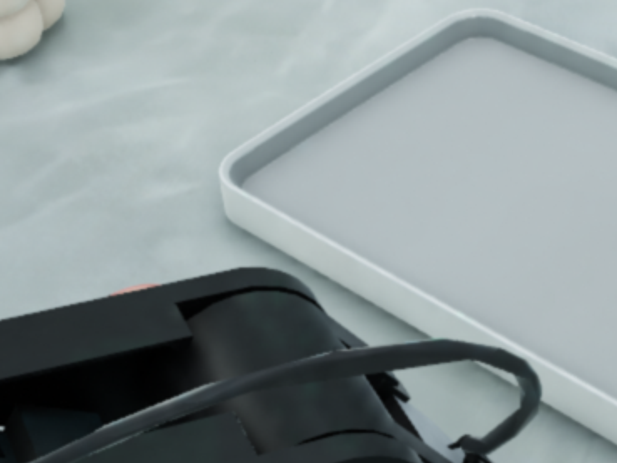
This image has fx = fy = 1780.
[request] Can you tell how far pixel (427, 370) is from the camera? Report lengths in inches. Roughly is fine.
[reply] 41
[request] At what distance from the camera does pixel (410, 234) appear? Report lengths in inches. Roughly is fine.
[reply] 44
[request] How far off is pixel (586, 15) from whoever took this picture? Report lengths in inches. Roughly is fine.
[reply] 52
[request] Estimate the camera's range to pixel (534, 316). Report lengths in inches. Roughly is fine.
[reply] 41
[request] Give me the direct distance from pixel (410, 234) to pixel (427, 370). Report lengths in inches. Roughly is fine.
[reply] 4
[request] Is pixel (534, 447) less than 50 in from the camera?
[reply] yes
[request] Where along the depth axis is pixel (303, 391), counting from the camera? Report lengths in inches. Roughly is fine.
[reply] 20
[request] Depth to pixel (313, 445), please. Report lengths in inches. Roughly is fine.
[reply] 19
